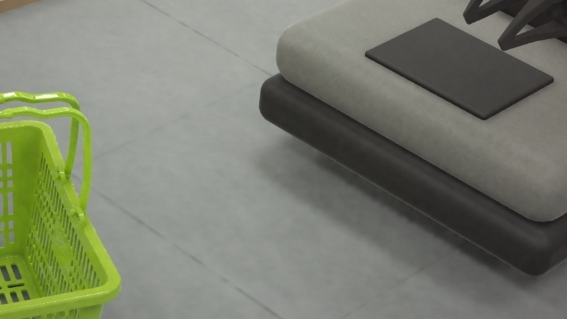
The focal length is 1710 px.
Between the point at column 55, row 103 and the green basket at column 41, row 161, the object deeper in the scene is the point at column 55, row 103.
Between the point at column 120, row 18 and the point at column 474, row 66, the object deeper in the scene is the point at column 120, row 18.
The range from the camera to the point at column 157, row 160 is 7.7 feet.
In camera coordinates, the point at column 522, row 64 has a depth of 7.3 feet.
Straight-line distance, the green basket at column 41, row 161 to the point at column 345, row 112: 1.4 feet.
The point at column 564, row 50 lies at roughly 7.5 feet from the camera.
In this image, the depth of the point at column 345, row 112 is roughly 7.3 feet.
